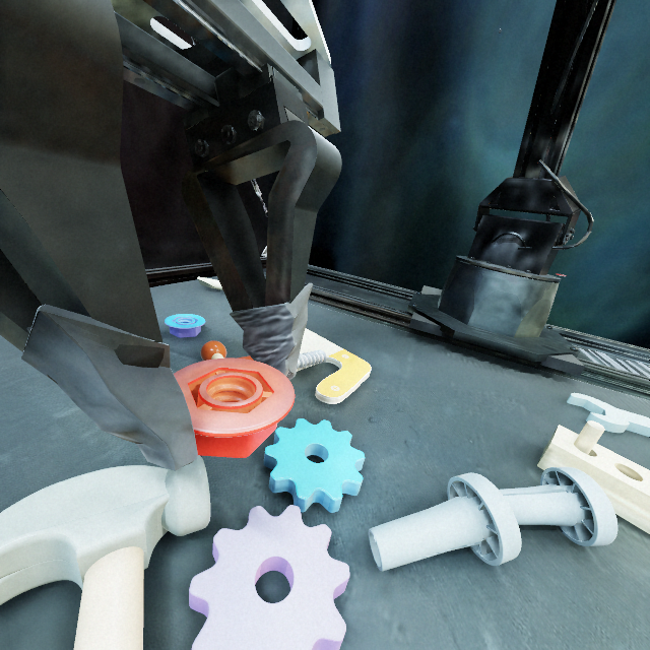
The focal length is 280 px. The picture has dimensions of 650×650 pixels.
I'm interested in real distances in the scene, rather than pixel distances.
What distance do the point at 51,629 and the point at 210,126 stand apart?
161 millimetres

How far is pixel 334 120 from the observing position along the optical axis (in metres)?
0.113

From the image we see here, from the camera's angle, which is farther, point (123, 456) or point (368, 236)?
point (368, 236)

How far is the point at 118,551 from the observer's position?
8.6cm

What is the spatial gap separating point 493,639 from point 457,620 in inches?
0.47

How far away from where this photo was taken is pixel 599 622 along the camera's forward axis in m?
0.108

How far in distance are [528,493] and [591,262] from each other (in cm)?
52.0

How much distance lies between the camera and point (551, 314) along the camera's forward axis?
52.8 centimetres

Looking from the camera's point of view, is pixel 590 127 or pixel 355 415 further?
pixel 590 127

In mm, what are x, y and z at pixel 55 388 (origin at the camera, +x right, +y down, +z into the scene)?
(-167, 39, 173)

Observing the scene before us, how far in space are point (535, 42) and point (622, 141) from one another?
20.9 centimetres

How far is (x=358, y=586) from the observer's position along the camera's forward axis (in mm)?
106

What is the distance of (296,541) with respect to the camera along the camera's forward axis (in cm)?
10.8

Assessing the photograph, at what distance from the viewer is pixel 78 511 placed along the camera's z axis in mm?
91

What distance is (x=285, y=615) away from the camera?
0.287 feet

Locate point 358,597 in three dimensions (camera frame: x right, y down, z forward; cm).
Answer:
(1.2, 10.0, 10.3)

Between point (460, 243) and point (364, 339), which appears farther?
point (460, 243)
